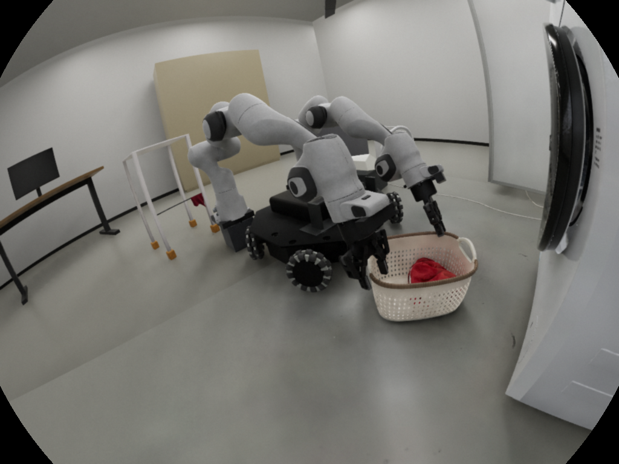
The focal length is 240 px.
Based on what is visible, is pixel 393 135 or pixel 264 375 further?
pixel 393 135

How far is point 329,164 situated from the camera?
433mm

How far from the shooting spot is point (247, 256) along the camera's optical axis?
1.059 meters

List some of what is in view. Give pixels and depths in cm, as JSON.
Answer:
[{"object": "laundry basket", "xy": [400, 306], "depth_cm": 53.1}]

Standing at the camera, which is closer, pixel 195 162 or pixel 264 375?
pixel 264 375

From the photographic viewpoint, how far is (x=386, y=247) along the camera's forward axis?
0.536 metres

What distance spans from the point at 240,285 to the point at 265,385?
44.8 cm

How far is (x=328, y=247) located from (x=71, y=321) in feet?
4.531

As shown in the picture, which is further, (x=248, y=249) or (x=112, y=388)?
(x=248, y=249)

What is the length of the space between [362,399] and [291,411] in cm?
15.4

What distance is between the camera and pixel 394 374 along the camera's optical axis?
444 millimetres

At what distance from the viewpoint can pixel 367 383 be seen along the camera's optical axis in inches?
17.33

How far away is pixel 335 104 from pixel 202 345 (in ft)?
3.132

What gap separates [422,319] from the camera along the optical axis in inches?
22.28

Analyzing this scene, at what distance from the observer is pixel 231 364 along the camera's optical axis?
1.784 feet

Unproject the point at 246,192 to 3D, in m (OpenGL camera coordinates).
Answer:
(-0.594, 0.372, -2.165)

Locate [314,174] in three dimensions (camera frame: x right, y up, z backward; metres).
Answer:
(0.010, 0.114, -0.463)

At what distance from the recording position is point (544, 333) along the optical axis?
0.689ft
